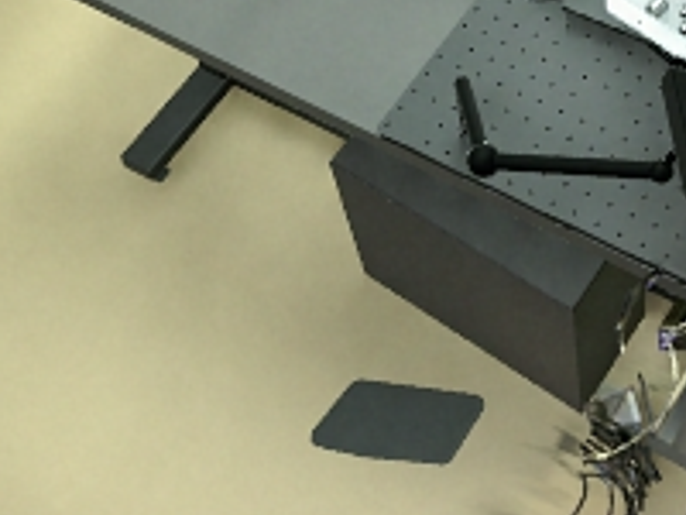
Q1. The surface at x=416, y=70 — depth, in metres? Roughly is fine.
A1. approximately 1.9 m

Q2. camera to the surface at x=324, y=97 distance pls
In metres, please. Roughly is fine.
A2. approximately 1.9 m

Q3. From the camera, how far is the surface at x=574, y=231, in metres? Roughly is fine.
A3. approximately 1.7 m

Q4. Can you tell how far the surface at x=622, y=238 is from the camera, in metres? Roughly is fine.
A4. approximately 1.7 m

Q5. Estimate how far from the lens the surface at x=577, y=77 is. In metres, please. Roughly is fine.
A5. approximately 1.8 m

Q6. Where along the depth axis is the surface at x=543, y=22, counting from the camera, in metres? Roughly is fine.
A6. approximately 1.9 m

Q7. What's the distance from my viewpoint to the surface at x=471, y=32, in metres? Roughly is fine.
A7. approximately 1.9 m

